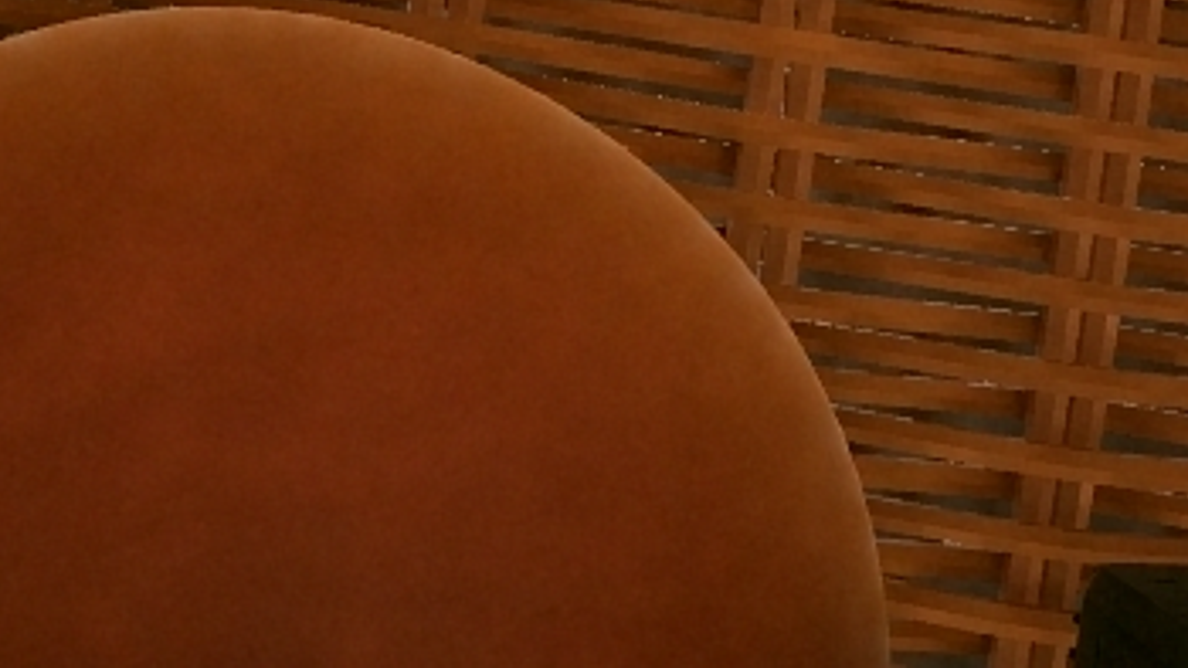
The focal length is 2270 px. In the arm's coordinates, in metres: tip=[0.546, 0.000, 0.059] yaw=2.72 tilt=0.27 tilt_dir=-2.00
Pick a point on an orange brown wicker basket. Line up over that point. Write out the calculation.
Orange brown wicker basket: at (1104, 157)
Going straight down, the gripper lands at: (232, 591)
Gap right in the image: about 0.056 m
Gap up in the image: about 0.027 m
Image right, in the arm's axes = (cos(yaw), sin(yaw)) = (cos(2.72), sin(2.72)) = (-0.912, 0.409)
Image up, in the arm's axes = (-sin(yaw), cos(yaw)) = (-0.409, -0.912)
Move = gap right * image right + gap up * image up = 0.056 * (-0.912, 0.409) + 0.027 * (-0.409, -0.912) = (-0.062, -0.002) m
Goal = tip + move = (0.546, 0.000) + (-0.062, -0.002) = (0.484, -0.002) m
Length of the move = sqrt((-0.062)^2 + (-0.002)^2) = 0.062 m
Lined up already (within 0.02 m)? 0.062 >= 0.02, so no
